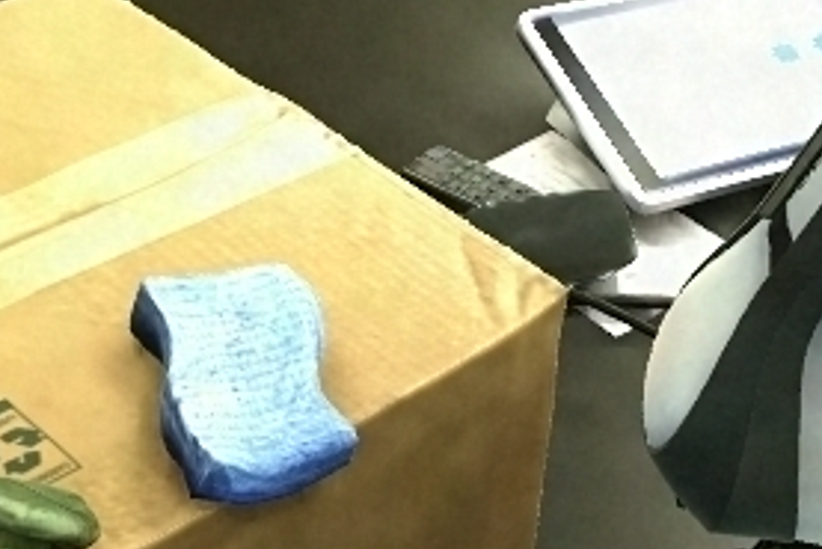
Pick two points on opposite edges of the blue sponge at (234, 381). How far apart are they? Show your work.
True size ≈ 6.3 cm
Edges: (160, 402), (323, 358)
Size in pixels = √((323 - 160)² + (402 - 358)²) = 169 px
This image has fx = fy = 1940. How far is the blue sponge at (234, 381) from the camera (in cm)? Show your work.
Depth = focal length · true size / size in pixels = 1940 · 6.3 / 169 = 72.3 cm
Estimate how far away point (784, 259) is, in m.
0.599
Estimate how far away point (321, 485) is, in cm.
74.1
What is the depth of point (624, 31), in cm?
140.5
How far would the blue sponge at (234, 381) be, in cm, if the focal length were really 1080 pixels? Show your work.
Depth = focal length · true size / size in pixels = 1080 · 6.3 / 169 = 40.3 cm
